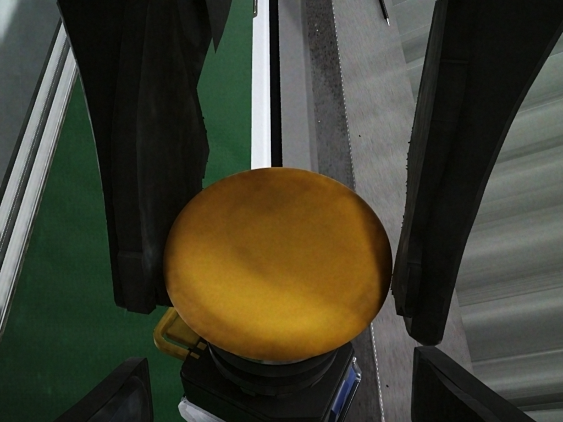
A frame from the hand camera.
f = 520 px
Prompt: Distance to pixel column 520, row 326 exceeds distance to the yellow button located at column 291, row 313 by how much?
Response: 0.886 m

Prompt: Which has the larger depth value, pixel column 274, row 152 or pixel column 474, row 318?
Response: pixel column 474, row 318

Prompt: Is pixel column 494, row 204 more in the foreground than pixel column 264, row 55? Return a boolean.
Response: false

